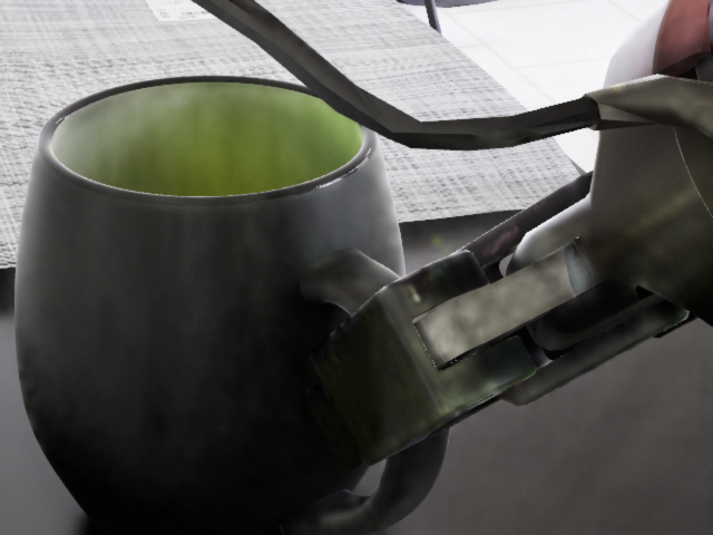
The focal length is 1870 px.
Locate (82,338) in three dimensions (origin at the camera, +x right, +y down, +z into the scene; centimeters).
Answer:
(-6.7, 1.7, 45.9)

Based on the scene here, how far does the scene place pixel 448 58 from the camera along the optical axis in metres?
0.830

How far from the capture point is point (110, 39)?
0.847 m

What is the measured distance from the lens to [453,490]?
0.532m

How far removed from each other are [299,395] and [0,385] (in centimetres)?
15.9

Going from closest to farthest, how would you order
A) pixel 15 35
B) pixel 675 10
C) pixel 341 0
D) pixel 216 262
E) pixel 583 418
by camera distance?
pixel 675 10 → pixel 216 262 → pixel 583 418 → pixel 15 35 → pixel 341 0

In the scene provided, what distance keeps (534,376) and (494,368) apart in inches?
1.68

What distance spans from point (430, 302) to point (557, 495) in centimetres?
20.2

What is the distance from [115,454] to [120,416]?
0.46 inches

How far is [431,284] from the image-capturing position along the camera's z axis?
13.46 inches

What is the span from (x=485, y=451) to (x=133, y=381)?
135mm

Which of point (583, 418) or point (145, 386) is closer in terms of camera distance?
point (145, 386)

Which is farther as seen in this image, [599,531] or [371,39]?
[371,39]

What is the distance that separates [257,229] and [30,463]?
0.138m

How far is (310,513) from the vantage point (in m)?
0.483

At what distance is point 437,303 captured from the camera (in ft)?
1.119

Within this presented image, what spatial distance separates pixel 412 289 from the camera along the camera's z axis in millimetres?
341

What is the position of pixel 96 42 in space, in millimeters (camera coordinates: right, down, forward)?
(-117, -101, 842)

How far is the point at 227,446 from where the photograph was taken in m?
0.462

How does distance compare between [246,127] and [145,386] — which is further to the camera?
[246,127]

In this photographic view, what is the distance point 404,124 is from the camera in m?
0.284

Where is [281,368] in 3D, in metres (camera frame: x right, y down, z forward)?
(-0.018, 0.025, 0.458)

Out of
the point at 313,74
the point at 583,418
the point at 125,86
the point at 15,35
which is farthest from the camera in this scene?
the point at 15,35
